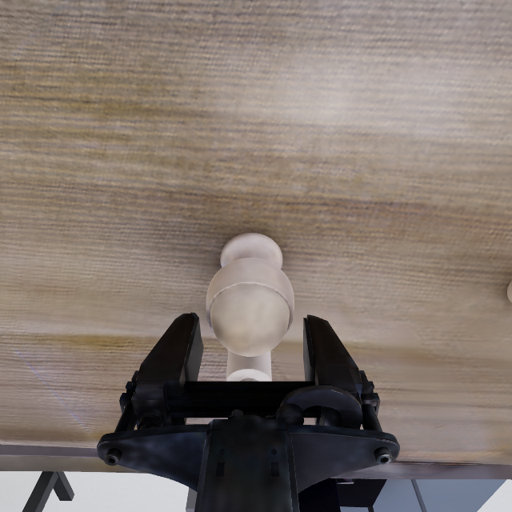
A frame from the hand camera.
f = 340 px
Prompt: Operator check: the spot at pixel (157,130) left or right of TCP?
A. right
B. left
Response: B

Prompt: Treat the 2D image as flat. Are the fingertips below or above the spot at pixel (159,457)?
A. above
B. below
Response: A

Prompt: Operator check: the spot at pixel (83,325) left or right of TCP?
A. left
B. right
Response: A

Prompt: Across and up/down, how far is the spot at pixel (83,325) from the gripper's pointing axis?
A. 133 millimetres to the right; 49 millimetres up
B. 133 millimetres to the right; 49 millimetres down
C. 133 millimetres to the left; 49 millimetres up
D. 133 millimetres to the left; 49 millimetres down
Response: D

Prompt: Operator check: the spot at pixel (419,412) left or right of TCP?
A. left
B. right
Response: B

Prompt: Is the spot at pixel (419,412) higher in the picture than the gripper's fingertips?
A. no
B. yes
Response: A

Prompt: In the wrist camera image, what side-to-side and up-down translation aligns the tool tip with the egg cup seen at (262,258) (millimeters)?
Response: 6 millimetres to the right; 18 millimetres up

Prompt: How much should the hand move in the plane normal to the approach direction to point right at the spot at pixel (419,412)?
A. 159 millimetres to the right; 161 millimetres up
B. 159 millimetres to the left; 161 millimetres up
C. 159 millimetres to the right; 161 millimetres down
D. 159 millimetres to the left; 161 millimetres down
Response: C

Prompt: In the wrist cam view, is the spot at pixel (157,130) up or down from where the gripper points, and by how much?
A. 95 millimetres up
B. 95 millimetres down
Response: A

